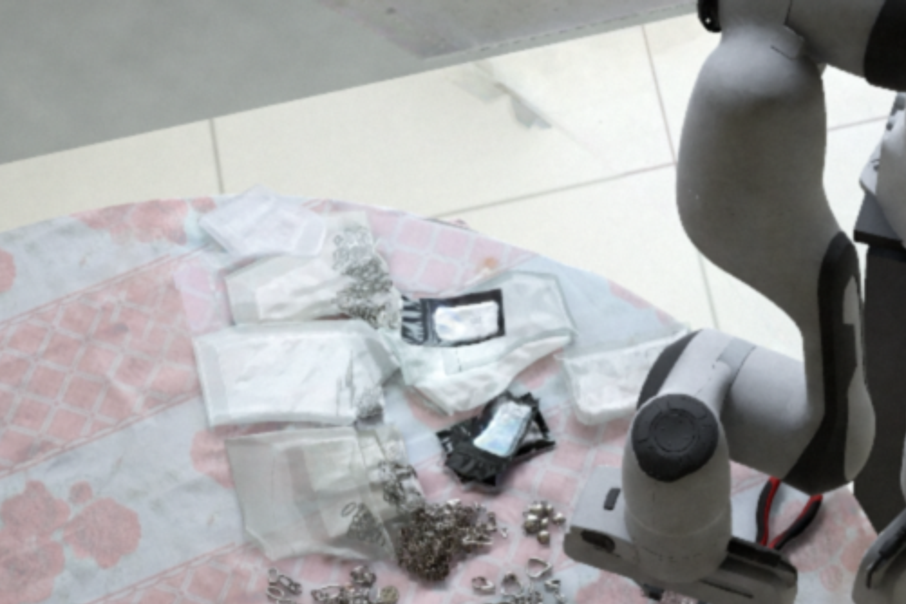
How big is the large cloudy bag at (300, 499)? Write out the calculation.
True size ≈ 11.7 cm
Edges: (242, 513), (368, 485)
Size in pixels = √((368 - 242)² + (513 - 485)²) = 129 px
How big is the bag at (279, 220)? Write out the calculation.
True size ≈ 12.1 cm
Edges: (197, 220), (325, 220)
Size in pixels = 325 - 197 = 128 px
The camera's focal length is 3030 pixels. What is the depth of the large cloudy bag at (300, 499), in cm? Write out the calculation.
Distance from the camera = focal length × true size / size in pixels = 3030 × 11.7 / 129 = 274.8 cm
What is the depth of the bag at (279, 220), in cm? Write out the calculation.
Distance from the camera = focal length × true size / size in pixels = 3030 × 12.1 / 128 = 286.4 cm
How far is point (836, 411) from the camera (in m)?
2.382
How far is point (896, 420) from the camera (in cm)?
306.0
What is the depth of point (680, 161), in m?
2.258
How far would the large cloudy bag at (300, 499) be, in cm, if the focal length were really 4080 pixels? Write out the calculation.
Distance from the camera = focal length × true size / size in pixels = 4080 × 11.7 / 129 = 370.0 cm
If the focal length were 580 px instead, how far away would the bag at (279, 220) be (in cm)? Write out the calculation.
Distance from the camera = focal length × true size / size in pixels = 580 × 12.1 / 128 = 54.8 cm
